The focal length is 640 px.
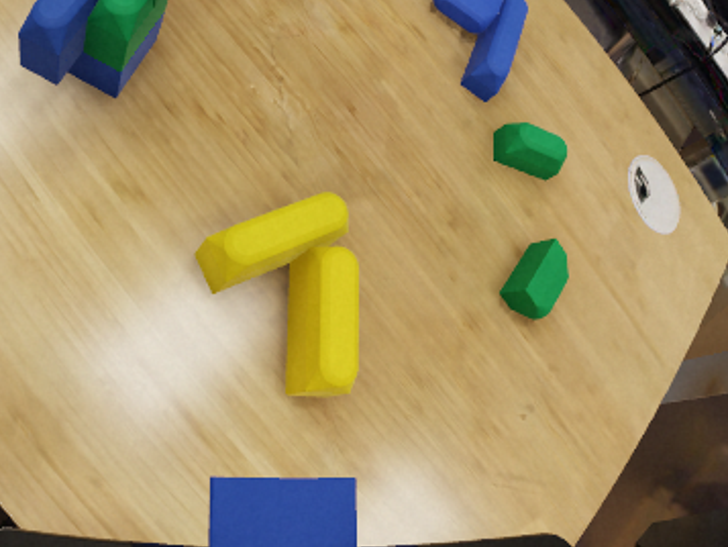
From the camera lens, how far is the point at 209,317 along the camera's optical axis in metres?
0.423

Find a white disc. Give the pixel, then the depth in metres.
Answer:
(665,213), 0.677 metres

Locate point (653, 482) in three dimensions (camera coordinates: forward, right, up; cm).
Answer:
(161.3, 81.7, -58.7)

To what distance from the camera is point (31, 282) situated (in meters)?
0.374

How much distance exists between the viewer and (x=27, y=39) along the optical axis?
33.4cm

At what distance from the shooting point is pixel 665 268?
65.6 cm

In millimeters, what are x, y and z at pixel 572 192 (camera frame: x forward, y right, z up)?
(613, 208, 78)

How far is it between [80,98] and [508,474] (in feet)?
1.449

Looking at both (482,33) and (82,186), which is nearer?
(82,186)

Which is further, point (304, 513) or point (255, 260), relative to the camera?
point (255, 260)

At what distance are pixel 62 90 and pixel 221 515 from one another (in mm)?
385

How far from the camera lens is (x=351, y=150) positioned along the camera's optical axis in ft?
1.665

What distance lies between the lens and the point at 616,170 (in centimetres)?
65.6

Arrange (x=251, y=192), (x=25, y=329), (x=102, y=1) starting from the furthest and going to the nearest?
(x=251, y=192)
(x=25, y=329)
(x=102, y=1)

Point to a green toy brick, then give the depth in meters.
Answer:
[537,152], 0.554 meters

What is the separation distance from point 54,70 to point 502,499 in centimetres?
45.9

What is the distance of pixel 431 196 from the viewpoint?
531 millimetres

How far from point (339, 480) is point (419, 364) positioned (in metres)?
0.358

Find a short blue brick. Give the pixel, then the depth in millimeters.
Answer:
(465, 7), 574 millimeters

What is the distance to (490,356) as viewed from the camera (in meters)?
0.519
